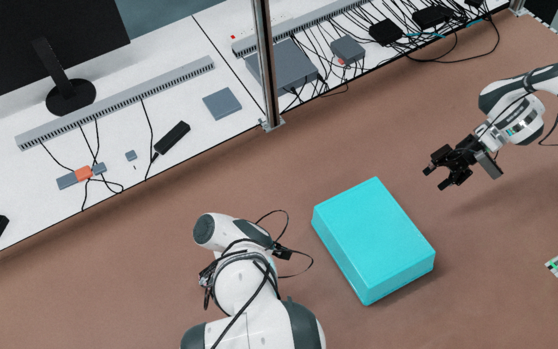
Q1. Checking: how far is the dark grey box @ column 286, row 53 from my camera right now? Answer in a sentence.
A1. The dark grey box @ column 286, row 53 is at a depth of 206 centimeters.

Q2. Need to know the nearer one: pixel column 444, row 162 or pixel column 474, row 23. Answer in a sentence.
A2. Measured from the camera, the closer of pixel column 444, row 162 and pixel column 474, row 23 is pixel column 444, row 162.

Q3. which is deeper the cyan plastic bin @ column 370, row 242 or pixel column 317, row 80
Answer in a sentence.
A3. For the cyan plastic bin @ column 370, row 242 versus pixel column 317, row 80, the deeper object is pixel column 317, row 80.

Q4. Please estimate how far the dark grey box @ column 286, row 53 lies from the cyan plastic bin @ column 370, row 242. Answer in a sentence.
A4. The Euclidean distance from the dark grey box @ column 286, row 53 to the cyan plastic bin @ column 370, row 242 measures 91 centimeters.

